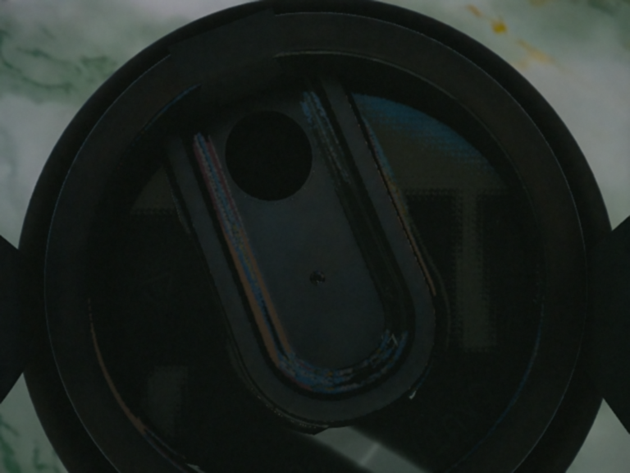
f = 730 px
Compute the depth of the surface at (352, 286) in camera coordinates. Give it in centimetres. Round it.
About 10 cm from the camera.
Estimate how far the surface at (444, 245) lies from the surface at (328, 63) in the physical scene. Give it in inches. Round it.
Around 1 in, point to point.
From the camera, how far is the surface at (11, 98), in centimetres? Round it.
About 16 cm.
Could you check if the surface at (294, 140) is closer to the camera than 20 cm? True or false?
true
